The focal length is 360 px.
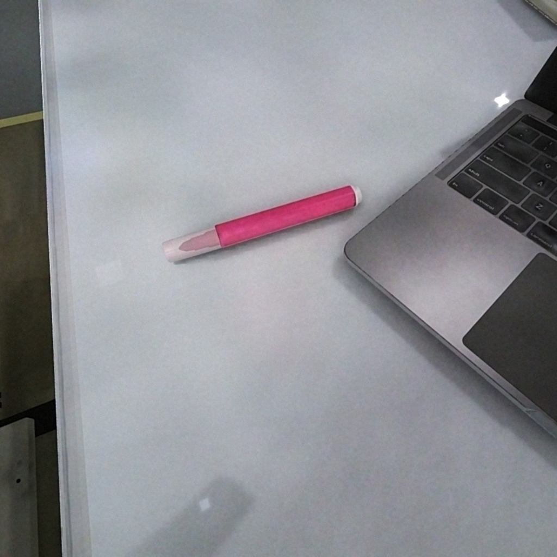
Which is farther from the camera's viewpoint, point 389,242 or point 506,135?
point 506,135

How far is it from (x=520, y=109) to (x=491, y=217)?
0.113 m

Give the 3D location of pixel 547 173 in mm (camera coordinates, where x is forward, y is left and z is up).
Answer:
(239, -178, 69)

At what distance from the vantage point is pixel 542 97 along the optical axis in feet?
0.876

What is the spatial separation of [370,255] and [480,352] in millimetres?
75

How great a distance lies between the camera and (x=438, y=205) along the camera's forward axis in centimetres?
22.7

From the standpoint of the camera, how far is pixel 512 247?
21.2 cm

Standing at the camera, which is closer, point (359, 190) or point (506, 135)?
point (359, 190)

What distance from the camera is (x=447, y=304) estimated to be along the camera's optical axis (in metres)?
0.195

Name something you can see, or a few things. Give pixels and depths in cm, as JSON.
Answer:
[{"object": "pink pen", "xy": [321, 206], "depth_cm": 22.6}]

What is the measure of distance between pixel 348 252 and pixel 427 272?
4.5cm

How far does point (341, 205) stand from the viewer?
229 mm

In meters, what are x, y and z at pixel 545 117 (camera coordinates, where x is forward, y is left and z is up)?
(0.265, -0.196, 0.118)

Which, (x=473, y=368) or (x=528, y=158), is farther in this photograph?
(x=528, y=158)

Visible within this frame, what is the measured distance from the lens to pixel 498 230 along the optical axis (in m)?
0.217

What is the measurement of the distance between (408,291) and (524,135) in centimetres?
16.1

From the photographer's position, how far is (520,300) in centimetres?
19.5

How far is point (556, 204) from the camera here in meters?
0.227
